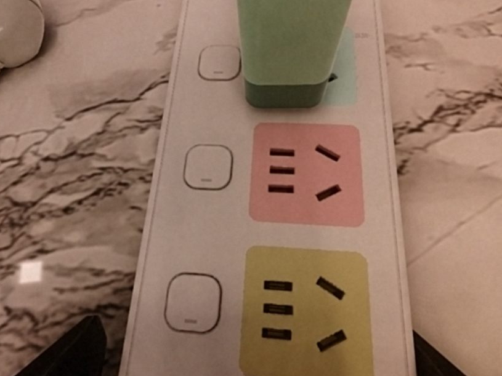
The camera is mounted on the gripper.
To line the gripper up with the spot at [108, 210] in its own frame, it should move 2.3 in left and 0.6 in up.
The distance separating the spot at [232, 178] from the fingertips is 2.0 in.
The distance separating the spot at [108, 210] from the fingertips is 3.0 in.
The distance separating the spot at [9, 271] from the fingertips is 4.0 in.
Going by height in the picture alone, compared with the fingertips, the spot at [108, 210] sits higher.
